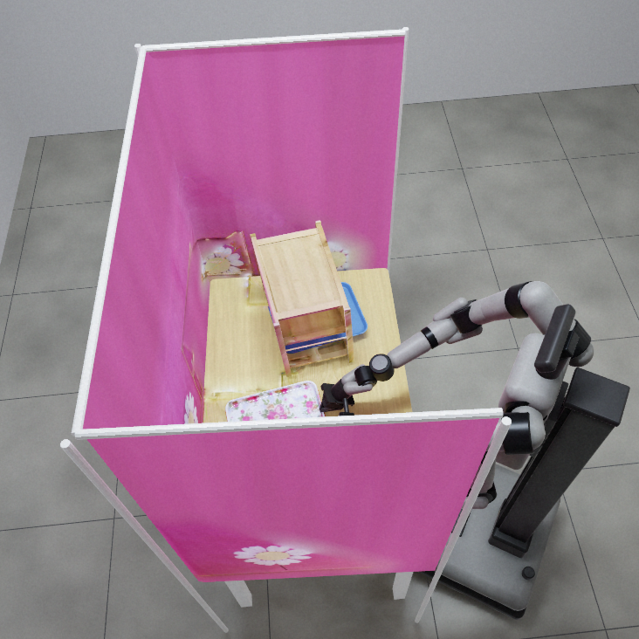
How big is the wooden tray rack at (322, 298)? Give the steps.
Actual size ≈ 42.3 cm
Edges: (289, 233), (323, 360)
Size in the image = √((323 - 289)² + (360 - 233)²) = 131 px
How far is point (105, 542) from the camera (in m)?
2.587
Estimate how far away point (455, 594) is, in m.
2.443
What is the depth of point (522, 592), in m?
2.264
